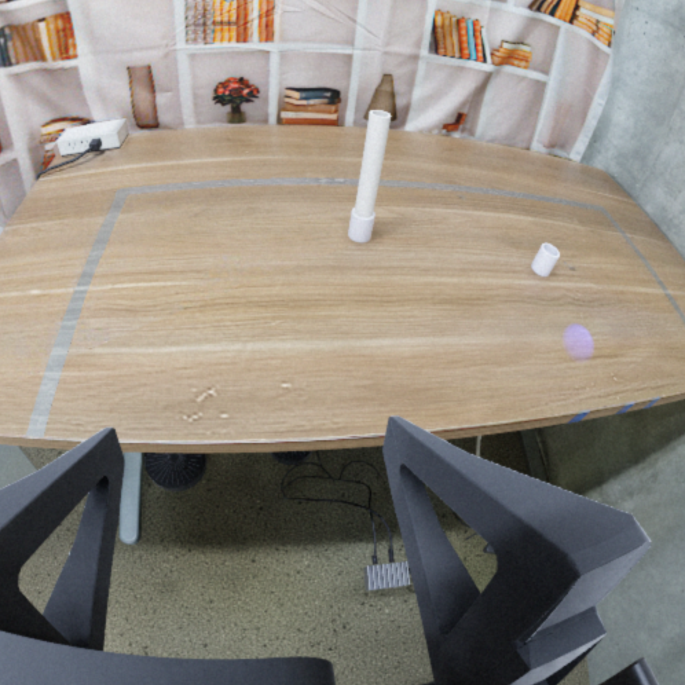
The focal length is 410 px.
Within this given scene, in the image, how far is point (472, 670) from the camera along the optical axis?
6.4cm

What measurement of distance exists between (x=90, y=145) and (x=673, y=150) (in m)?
1.371

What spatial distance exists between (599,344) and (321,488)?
36.69 inches

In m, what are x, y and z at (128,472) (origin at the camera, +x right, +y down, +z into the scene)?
(-0.650, 0.409, 1.096)

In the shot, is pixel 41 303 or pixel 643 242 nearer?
pixel 41 303

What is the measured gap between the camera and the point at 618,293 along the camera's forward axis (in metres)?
0.613

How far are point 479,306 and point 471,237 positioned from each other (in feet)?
0.512

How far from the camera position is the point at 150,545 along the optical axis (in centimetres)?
100.5

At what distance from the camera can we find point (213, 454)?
1.223 meters

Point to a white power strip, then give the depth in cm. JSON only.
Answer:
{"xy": [85, 135], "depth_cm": 65.5}

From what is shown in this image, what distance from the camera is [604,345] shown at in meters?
0.525

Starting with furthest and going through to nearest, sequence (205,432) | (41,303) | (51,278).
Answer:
(51,278), (41,303), (205,432)

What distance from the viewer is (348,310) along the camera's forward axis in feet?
1.606

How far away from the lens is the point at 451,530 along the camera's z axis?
118.4cm

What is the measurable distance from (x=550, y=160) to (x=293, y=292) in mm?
880

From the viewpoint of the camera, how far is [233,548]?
1.054 meters

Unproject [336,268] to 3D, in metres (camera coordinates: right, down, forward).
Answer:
(-0.007, -0.096, 0.532)

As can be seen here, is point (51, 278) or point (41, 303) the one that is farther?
point (51, 278)

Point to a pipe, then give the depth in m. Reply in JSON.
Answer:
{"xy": [366, 205], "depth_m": 0.526}
